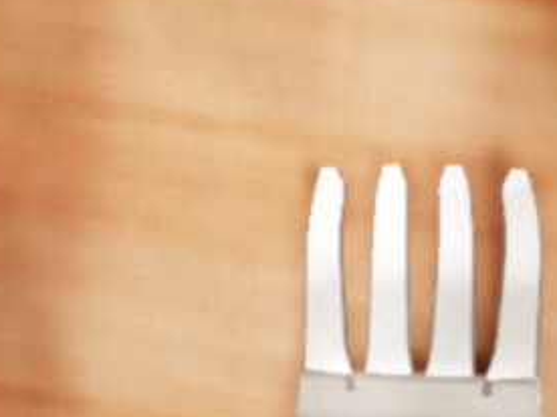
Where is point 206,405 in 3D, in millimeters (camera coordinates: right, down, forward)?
(-8, 22, 174)

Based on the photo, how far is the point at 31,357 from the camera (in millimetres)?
178

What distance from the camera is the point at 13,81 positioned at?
182mm

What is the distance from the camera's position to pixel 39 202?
18.0cm

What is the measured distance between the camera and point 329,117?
0.174 meters

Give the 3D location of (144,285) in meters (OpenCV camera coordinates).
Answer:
(-0.015, 0.008, 0.176)

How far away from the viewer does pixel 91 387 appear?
0.176m

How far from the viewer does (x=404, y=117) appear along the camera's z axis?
17.3 centimetres

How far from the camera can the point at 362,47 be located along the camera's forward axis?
17.5cm

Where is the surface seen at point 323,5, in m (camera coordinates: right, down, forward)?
(0.005, -0.023, 0.176)

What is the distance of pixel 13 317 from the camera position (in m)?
0.179

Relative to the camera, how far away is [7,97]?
18.2 centimetres
